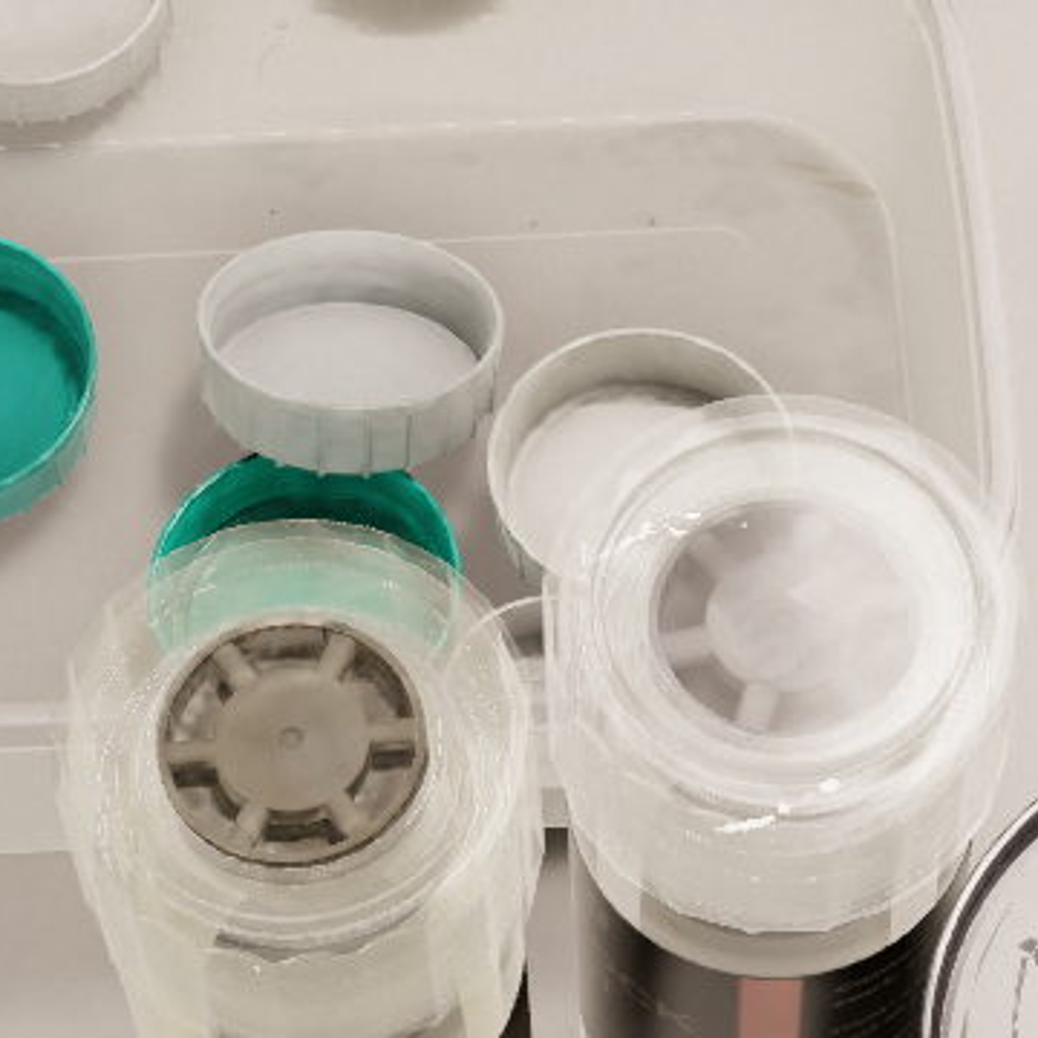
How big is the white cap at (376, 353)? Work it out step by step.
True size ~ 3.9 cm
Endpoints: (199, 343), (498, 361)
Size in pixels = sqrt((498 - 199)**2 + (361 - 343)**2) = 300 px
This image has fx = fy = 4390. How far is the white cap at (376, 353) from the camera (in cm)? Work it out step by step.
Distance = focal length * true size / size in pixels = 4390 * 3.9 / 300 = 57.1 cm
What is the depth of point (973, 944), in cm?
43.9
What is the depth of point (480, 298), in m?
0.58
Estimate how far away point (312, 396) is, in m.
0.58
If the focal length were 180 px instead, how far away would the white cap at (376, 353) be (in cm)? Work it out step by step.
Distance = focal length * true size / size in pixels = 180 * 3.9 / 300 = 2.3 cm
